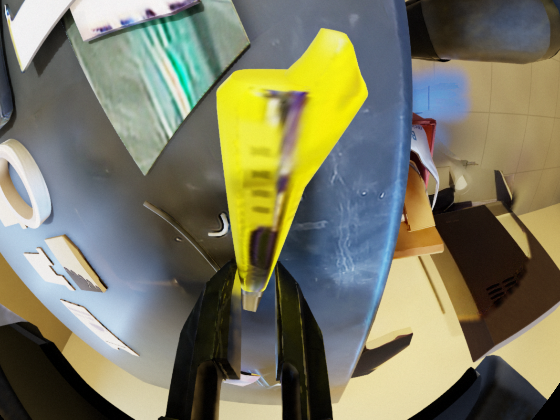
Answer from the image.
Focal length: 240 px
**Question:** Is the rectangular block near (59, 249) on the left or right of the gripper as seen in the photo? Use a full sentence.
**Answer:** Relative to the gripper, the rectangular block near (59, 249) is on the left.

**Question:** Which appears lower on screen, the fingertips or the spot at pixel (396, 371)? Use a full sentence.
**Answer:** The spot at pixel (396, 371) is lower in the photo.

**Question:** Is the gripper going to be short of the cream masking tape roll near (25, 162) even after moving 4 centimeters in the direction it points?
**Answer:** Yes

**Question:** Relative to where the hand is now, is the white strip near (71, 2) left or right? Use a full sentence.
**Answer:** With respect to the fingers, the white strip near (71, 2) is located on the left.

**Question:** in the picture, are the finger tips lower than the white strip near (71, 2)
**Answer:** Yes.

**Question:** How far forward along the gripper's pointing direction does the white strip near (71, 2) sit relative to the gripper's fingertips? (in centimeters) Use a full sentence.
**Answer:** The axial distance from the jaws to the white strip near (71, 2) is 3.9 centimeters.

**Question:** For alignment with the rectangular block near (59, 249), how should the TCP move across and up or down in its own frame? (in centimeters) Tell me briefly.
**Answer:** Go 24.0 centimeters to the left and 7.8 centimeters down.

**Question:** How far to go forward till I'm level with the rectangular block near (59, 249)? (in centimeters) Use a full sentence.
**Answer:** Along the gripper's pointing direction, the rectangular block near (59, 249) lies ahead of the fingertips by 6.2 centimeters.

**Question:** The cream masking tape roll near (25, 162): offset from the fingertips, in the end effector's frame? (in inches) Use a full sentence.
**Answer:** The gripper should go 8.4 inches to the left, 1.5 inches up and 2.1 inches forward.

